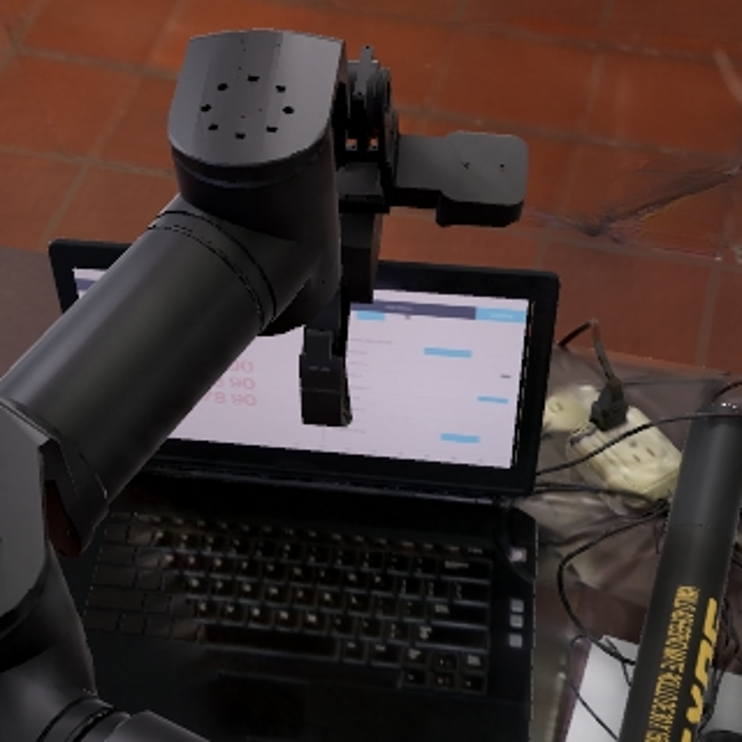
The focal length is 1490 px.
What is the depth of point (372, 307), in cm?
101.9
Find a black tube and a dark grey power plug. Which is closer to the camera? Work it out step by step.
Black tube: at (671, 717), depth ≈ 98.7 cm
Dark grey power plug: at (615, 404), depth ≈ 116.3 cm
Depths: 98.7 < 116.3
Closer: black tube
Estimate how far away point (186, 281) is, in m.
0.683
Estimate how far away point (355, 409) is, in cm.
110.1
